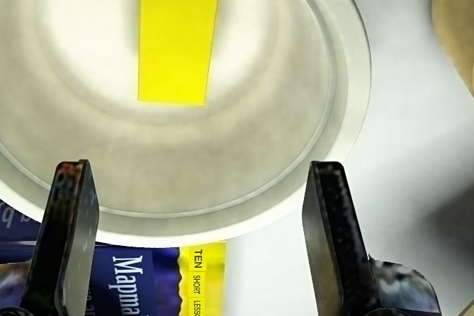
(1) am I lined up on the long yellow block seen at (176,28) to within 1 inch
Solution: Yes
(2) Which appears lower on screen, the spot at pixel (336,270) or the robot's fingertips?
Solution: In the picture, the spot at pixel (336,270) appears lower than the robot's fingertips.
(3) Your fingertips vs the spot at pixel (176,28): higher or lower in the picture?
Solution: The fingertips are lower in the picture.
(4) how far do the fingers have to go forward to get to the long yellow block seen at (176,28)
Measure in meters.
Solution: Close to 0.084 meters.
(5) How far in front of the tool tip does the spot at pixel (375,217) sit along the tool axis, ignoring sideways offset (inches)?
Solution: 4.6 inches.
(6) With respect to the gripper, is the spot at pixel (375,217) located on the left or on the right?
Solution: Confirmed: right.
